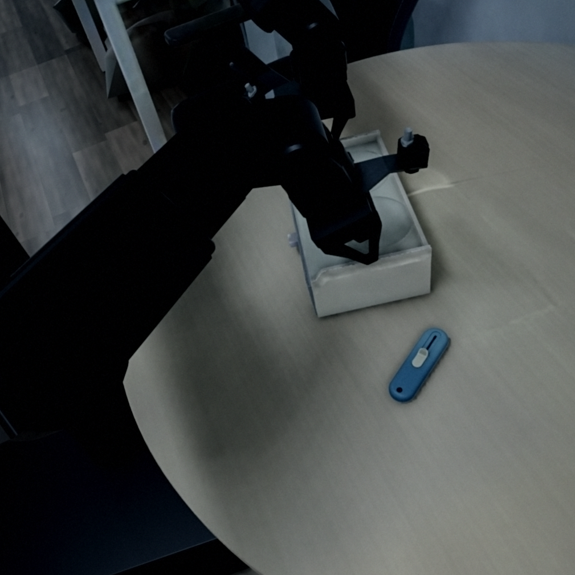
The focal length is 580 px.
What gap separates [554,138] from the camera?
0.89 meters

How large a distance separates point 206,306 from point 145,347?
96 millimetres

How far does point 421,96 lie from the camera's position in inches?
39.90

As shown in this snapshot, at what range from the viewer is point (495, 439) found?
601 millimetres

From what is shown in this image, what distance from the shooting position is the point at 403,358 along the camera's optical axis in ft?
2.24

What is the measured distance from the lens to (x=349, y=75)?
3.594 feet

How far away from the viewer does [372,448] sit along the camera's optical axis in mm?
617

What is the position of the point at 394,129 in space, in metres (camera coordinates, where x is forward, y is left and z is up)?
(0.967, -0.177, 0.262)

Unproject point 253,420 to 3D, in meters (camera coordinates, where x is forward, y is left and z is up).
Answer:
(0.661, 0.038, -0.151)

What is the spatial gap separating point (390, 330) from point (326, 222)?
19.6cm

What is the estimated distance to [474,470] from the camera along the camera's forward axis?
0.58m

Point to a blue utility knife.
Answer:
[415, 363]

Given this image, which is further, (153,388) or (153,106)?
(153,106)

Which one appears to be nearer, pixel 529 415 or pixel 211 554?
pixel 529 415

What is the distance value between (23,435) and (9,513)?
0.96 m

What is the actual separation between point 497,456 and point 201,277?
44.5cm

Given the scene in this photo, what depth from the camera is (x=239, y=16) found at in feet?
5.18

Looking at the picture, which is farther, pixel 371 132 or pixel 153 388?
pixel 371 132
